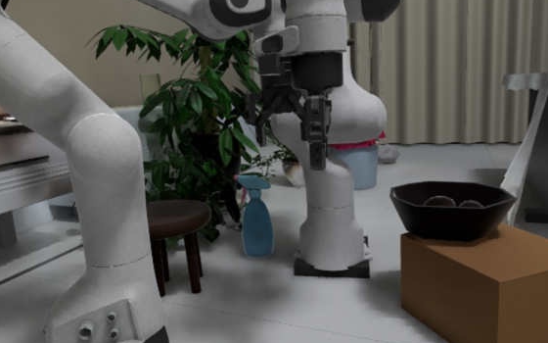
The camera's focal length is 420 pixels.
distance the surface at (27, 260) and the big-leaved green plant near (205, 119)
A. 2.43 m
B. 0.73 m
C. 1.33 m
B
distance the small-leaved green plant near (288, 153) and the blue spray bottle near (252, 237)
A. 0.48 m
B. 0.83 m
B
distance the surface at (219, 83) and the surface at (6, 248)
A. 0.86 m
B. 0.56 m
A
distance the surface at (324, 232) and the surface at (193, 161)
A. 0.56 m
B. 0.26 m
A
